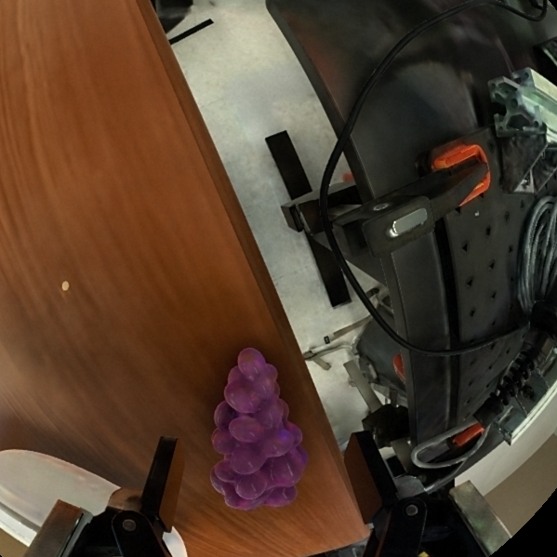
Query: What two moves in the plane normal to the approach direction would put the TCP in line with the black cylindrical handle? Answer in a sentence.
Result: Centering the claw on the black cylindrical handle means moving it 196 millimetres to the right and 39 millimetres up.
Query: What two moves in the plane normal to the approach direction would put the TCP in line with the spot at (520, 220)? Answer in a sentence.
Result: Centering the claw on the spot at (520, 220) means moving it 192 millimetres to the right and 95 millimetres up.
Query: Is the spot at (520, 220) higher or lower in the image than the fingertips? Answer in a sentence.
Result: In the image, the spot at (520, 220) appears higher than the fingertips.
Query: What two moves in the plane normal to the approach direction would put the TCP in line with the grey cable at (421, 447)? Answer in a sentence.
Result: Centering the claw on the grey cable at (421, 447) means moving it 133 millimetres to the right and 85 millimetres down.
